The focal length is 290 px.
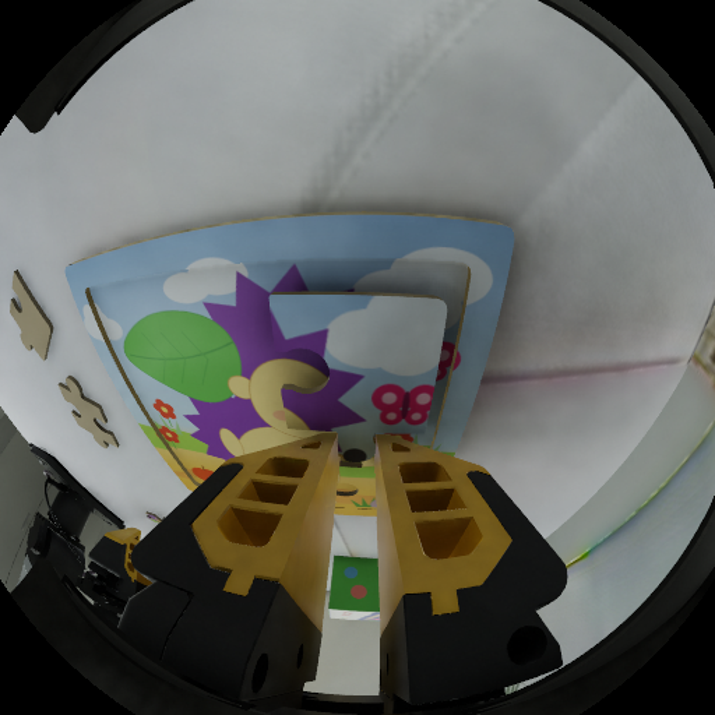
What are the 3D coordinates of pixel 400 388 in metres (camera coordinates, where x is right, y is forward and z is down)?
(0.011, 0.077, 0.008)

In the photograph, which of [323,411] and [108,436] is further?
[108,436]

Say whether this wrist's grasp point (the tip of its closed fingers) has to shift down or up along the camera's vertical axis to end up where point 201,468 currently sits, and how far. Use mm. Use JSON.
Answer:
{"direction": "down", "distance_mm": 32}

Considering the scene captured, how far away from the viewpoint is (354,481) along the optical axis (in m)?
0.122

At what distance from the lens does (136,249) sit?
0.207ft

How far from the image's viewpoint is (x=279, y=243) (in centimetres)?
6.3

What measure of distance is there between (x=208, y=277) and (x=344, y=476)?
0.096 meters

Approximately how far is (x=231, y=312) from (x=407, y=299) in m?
0.050

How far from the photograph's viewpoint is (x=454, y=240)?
6.0 centimetres

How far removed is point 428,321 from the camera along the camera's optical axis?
6.7 centimetres

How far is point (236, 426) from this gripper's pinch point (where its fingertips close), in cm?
5.1

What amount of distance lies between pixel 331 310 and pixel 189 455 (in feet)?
0.397

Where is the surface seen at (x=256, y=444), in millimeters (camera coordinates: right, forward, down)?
(-43, 115, 37)

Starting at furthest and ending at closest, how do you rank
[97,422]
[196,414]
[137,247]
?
1. [97,422]
2. [196,414]
3. [137,247]

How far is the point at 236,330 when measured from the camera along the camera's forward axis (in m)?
0.081

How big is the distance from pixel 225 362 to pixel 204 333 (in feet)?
0.040

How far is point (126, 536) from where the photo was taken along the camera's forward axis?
0.187 m

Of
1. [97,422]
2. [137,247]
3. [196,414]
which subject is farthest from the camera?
[97,422]

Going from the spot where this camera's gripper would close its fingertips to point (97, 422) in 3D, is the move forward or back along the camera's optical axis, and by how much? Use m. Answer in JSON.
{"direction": "forward", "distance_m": 0.037}

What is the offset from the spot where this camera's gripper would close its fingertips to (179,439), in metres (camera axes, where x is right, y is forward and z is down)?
(-0.087, 0.028, 0.011)

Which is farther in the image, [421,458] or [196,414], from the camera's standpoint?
[196,414]

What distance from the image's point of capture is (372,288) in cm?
7.2

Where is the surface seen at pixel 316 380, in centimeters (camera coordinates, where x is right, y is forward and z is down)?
(-1.3, 9.1, 0.7)

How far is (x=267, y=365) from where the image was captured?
0.291 feet

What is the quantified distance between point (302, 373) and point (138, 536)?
0.307 m

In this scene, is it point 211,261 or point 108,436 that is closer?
point 211,261

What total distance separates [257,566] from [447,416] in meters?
0.077
